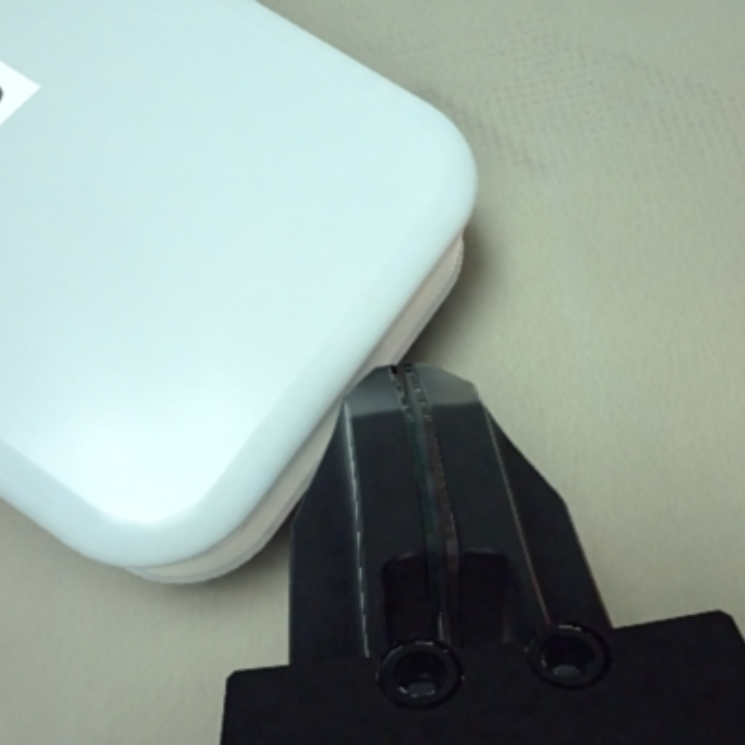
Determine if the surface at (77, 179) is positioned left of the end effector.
yep
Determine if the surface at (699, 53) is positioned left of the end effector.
nope
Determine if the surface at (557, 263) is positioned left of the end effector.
nope
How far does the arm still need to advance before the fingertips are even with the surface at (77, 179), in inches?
0.6 inches ahead.
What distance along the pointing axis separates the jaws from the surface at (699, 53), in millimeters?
69 millimeters forward.
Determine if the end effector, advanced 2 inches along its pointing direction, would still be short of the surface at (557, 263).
nope
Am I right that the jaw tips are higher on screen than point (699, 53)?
Nope.
